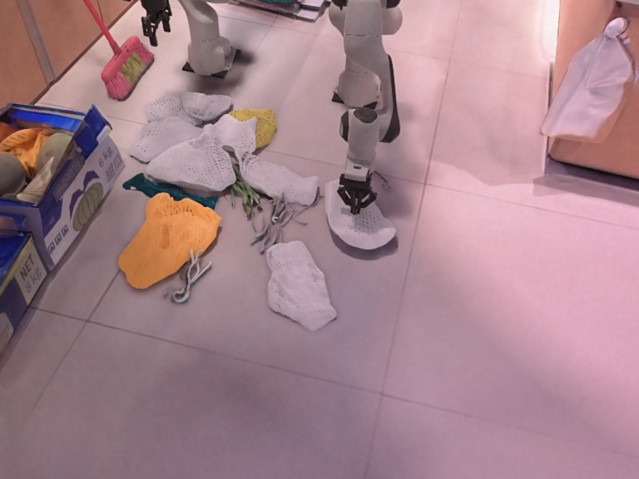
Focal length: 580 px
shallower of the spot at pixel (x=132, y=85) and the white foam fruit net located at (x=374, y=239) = The white foam fruit net located at (x=374, y=239).
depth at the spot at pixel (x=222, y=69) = 2.33 meters.
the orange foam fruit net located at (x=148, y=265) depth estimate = 1.66 meters.
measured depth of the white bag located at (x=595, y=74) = 1.69 meters.
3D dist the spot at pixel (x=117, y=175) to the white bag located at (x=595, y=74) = 1.52 meters.
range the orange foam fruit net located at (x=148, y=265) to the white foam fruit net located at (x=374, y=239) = 0.65 meters.
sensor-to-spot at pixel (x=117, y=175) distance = 1.93 meters.
